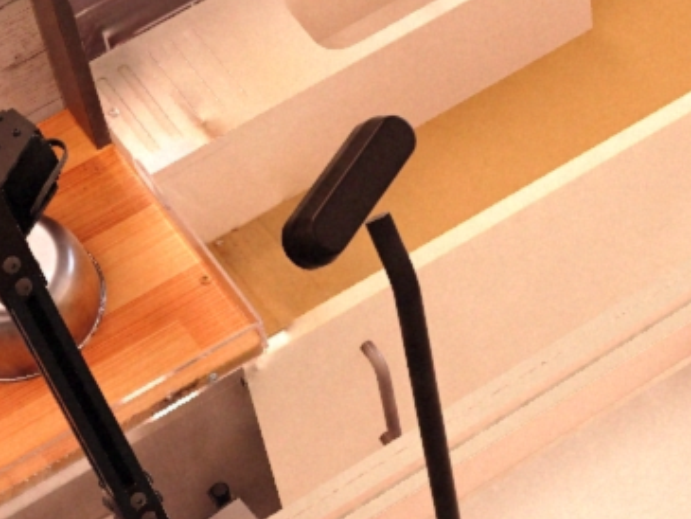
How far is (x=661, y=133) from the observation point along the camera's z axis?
5.972 feet

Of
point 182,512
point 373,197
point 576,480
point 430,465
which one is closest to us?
point 373,197

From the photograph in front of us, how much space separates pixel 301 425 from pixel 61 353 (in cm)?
53.0

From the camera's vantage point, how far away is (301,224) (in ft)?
4.050

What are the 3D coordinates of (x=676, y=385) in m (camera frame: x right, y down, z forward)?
(0.210, 0.080, 1.655)

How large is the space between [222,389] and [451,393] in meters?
0.253

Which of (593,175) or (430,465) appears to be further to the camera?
(593,175)

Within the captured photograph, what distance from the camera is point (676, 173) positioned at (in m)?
1.866

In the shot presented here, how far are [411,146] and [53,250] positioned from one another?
44.7cm

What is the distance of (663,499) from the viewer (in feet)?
5.275

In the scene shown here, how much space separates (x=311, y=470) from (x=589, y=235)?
10.25 inches

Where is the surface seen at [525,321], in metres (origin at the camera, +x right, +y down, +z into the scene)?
(0.130, 0.045, 1.892)

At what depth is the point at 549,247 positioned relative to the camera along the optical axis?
1.842 metres

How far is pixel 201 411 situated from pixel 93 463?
361 millimetres

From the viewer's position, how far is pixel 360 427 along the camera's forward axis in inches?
73.57

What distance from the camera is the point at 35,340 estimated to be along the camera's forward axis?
1294 millimetres

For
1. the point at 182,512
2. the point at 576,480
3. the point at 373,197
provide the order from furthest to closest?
the point at 182,512, the point at 576,480, the point at 373,197

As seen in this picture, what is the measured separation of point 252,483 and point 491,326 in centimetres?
21.1

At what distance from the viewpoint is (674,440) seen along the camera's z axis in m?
1.631

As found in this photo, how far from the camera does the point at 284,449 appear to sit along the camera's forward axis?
1.835 m

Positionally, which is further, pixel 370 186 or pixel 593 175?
pixel 593 175

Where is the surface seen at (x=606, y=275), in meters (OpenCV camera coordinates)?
(0.191, 0.012, 1.910)

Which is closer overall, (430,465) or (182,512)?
(430,465)
